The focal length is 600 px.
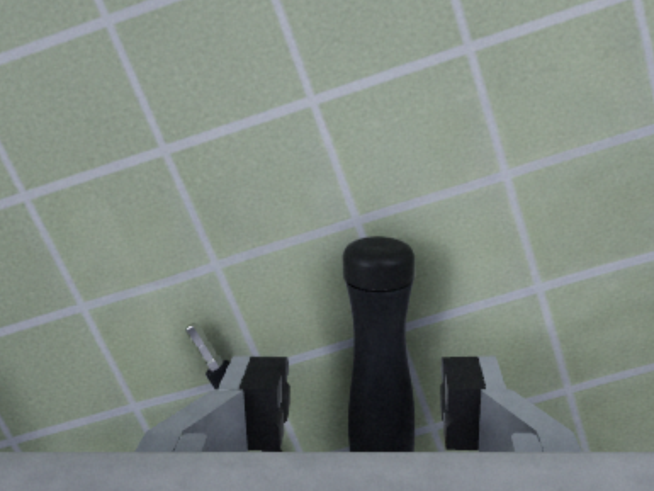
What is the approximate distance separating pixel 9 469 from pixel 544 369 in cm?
14.9

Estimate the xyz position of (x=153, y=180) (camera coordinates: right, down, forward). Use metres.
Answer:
(-0.051, -0.021, 0.187)

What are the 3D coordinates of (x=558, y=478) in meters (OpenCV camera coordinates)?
(0.042, 0.040, 0.109)

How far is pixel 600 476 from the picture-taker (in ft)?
0.36

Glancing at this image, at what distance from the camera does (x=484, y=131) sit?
16.9 cm

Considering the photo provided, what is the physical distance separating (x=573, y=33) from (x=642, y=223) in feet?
0.20

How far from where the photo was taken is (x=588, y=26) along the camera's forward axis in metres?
0.15

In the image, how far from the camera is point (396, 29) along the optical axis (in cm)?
16.0

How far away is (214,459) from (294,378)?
0.293 feet

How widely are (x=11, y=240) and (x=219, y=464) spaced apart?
0.12 meters

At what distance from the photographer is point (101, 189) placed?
19.0cm

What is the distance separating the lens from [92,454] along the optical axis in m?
0.12

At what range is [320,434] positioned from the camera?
0.711ft

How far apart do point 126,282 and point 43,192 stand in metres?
0.04

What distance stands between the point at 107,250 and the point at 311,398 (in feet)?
0.27

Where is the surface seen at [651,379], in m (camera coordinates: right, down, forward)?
(0.108, 0.043, 0.195)

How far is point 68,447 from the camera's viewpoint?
231mm

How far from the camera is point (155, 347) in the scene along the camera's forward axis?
0.689ft
